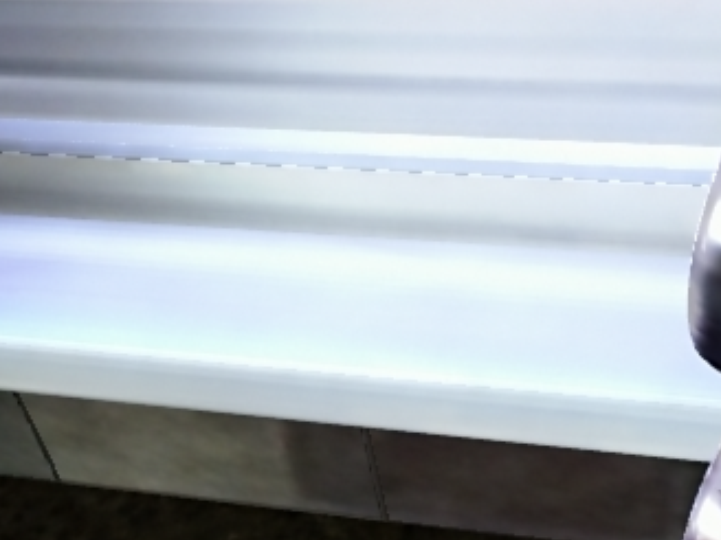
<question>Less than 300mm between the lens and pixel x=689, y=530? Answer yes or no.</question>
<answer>yes</answer>
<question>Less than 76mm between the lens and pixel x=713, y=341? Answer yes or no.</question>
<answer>no</answer>
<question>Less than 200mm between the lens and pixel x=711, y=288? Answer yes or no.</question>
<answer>yes</answer>
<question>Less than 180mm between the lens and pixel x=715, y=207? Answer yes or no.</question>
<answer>yes</answer>
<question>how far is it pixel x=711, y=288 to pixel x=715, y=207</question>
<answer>Just about 9mm.</answer>
